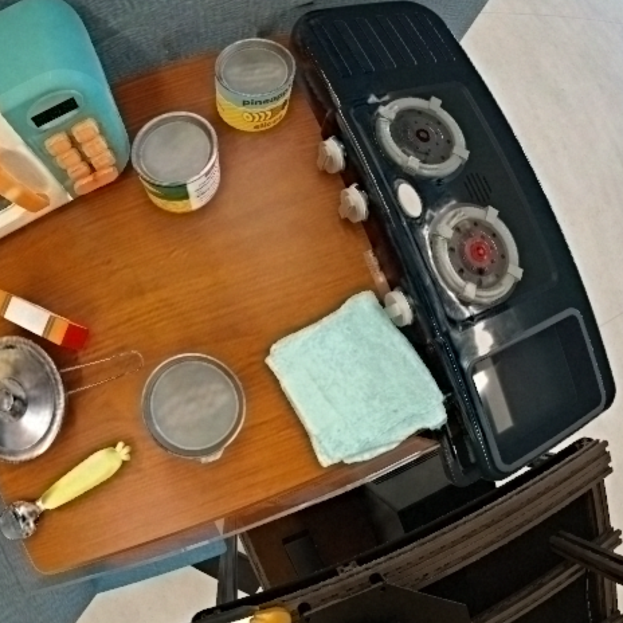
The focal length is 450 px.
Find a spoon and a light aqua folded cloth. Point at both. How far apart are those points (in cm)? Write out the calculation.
Spoon: pixel (98, 470), depth ≈ 31.2 cm
Light aqua folded cloth: pixel (339, 355), depth ≈ 35.6 cm
Difference across the image ≈ 20.7 cm
Depth difference = 35.6 - 31.2 = 4.4 cm
Distance = √(difference across the image² + depth difference²) = √(20.7² + 4.4²) = 21.2 cm
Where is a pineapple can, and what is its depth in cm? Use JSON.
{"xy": [257, 101], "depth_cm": 32.2}
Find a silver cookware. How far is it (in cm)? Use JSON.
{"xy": [12, 377], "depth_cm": 29.8}
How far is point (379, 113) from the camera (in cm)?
33.1
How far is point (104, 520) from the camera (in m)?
0.328
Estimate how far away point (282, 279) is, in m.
0.363
